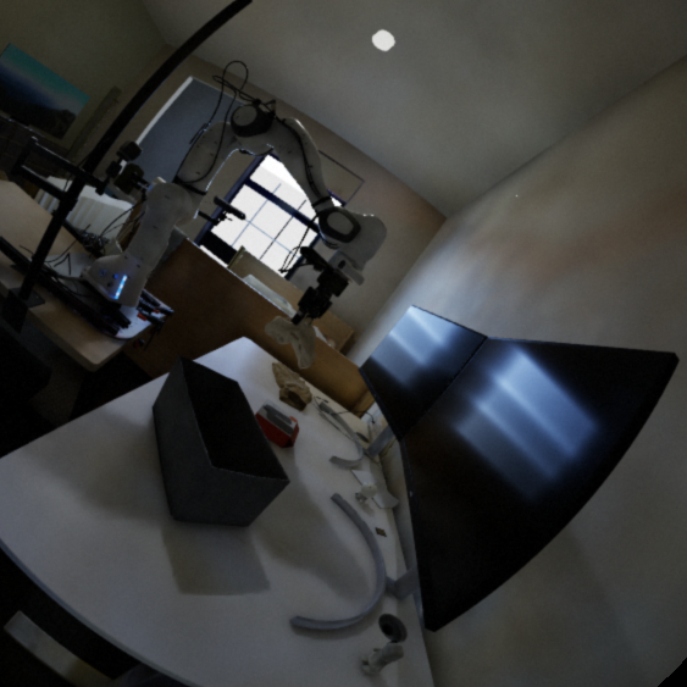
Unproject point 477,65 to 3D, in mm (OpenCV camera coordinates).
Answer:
(839, -1666, 1412)

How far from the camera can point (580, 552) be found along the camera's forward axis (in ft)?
1.176

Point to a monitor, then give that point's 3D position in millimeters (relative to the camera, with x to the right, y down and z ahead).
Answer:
(491,420), at (239, 126, 497)

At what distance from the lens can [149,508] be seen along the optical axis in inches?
15.29

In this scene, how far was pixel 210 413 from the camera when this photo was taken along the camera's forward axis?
682 mm

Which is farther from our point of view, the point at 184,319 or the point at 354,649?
the point at 184,319

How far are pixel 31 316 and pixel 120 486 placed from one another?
505 mm

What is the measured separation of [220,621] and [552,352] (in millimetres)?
603

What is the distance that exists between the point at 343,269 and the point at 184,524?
0.632m

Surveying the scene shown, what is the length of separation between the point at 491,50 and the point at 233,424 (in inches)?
86.18

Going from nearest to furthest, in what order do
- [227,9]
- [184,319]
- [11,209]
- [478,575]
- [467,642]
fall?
[478,575]
[467,642]
[227,9]
[11,209]
[184,319]

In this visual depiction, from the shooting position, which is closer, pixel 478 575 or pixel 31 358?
pixel 478 575

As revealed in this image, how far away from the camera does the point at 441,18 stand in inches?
47.78

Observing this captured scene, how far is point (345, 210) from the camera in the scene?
814 mm

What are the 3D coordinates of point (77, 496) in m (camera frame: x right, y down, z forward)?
(-0.343, 0.205, 0.307)

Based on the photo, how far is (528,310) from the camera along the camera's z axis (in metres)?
0.964

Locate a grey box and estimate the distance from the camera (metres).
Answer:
(188, 408), 0.476 metres

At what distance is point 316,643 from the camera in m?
0.345

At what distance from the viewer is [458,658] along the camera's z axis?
375 millimetres
